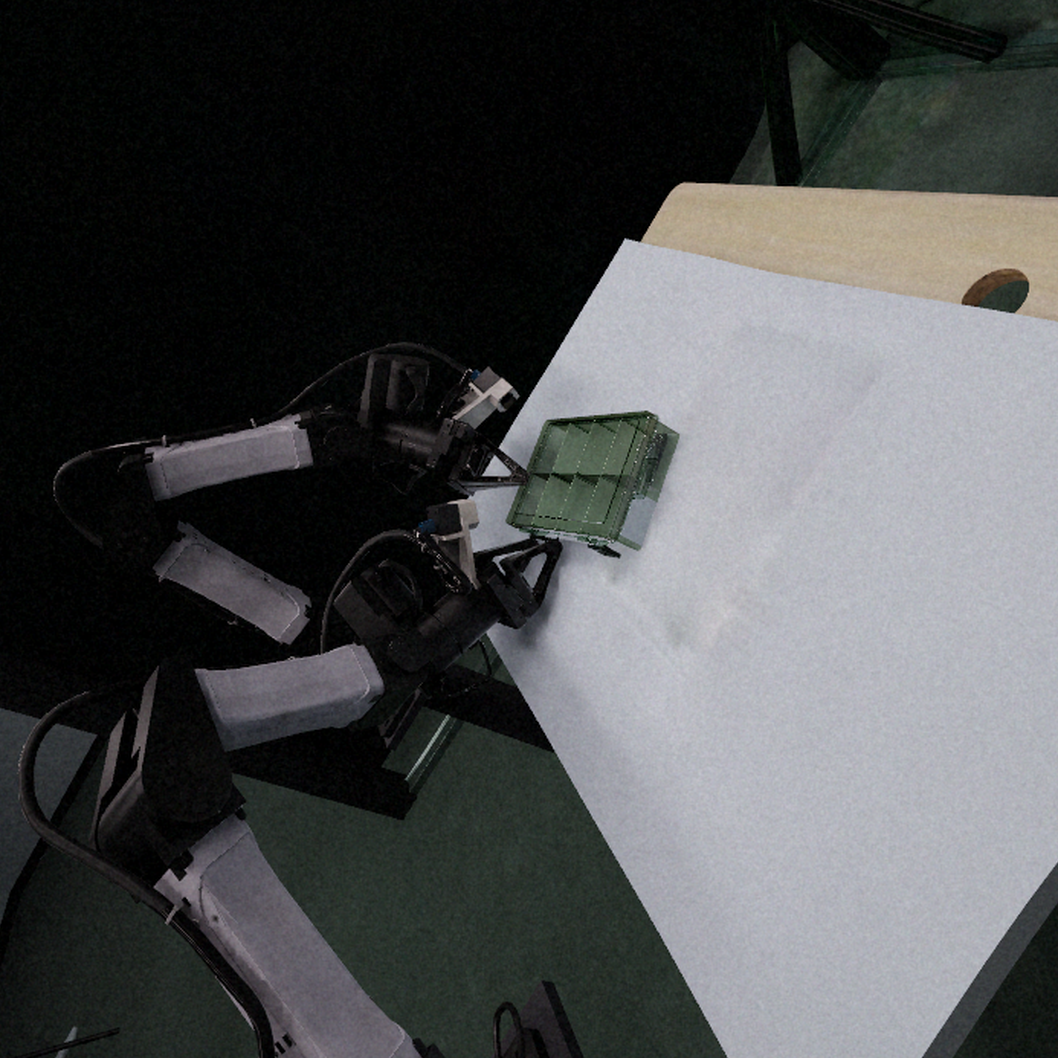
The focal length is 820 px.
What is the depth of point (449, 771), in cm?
205.4
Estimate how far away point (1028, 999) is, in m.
0.902
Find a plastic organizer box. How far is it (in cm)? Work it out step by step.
Location: (565, 492)
Edge pixels: (571, 540), (614, 413)
Apparent span = sqrt((614 - 571)^2 + (540 - 413)^2) = 134 px
Real span: about 13.7 cm
Distance from the camera = focal length * real span / apparent span = 820 * 13.7 / 134 = 83.8 cm
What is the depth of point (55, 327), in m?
1.689
